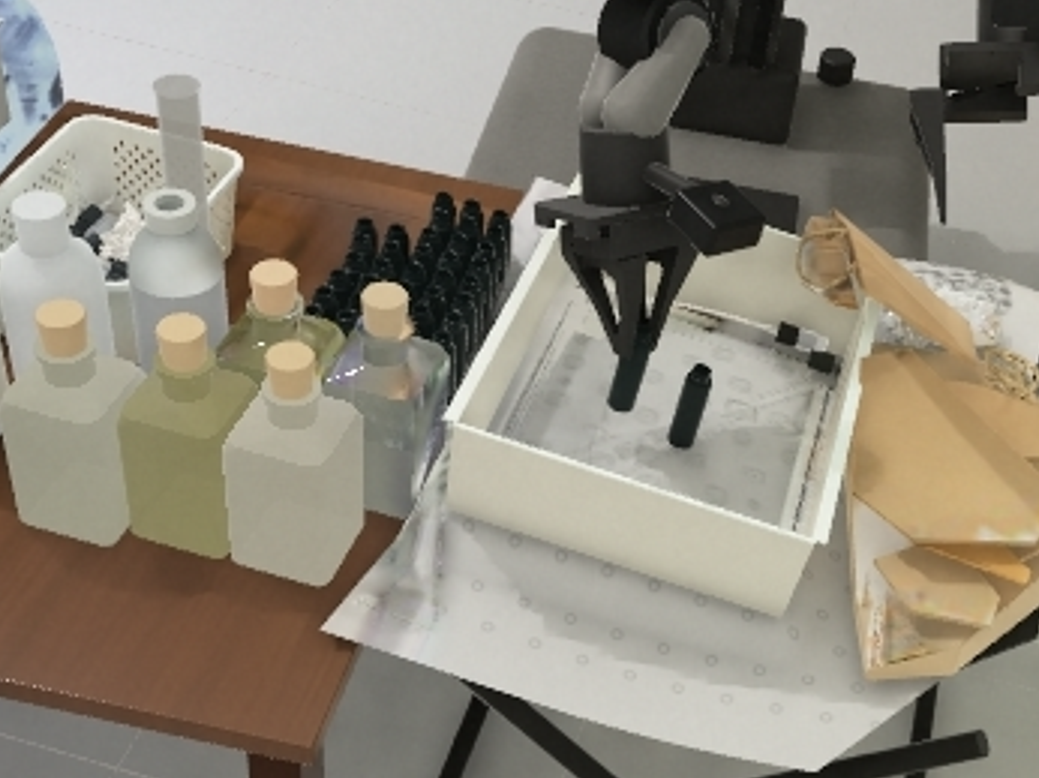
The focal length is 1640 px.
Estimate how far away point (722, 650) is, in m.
1.009
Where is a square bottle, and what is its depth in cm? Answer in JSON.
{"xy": [82, 470], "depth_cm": 95.8}
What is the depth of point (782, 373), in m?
1.201
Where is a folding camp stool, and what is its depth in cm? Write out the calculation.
Location: (442, 596)
Edge pixels: (351, 591), (934, 768)
Size in the image = √((934 − 351)² + (768 − 591)²) = 609 px
Real size ≈ 37.9 cm
Distance = focal length × real size ÷ size in the image = 1640 × 37.9 ÷ 609 = 102.1 cm
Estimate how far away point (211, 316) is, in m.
1.028
